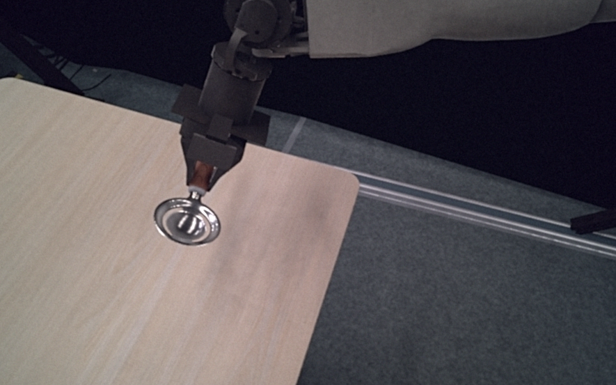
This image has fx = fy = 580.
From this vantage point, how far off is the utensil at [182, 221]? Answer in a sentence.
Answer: The utensil at [182, 221] sits about 0.648 m away.
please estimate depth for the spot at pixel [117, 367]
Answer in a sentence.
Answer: I'd estimate 0.635 m.
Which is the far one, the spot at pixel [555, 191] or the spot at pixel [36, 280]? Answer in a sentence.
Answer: The spot at pixel [555, 191] is deeper.
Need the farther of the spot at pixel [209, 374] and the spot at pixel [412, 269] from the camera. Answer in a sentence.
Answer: It would be the spot at pixel [412, 269].
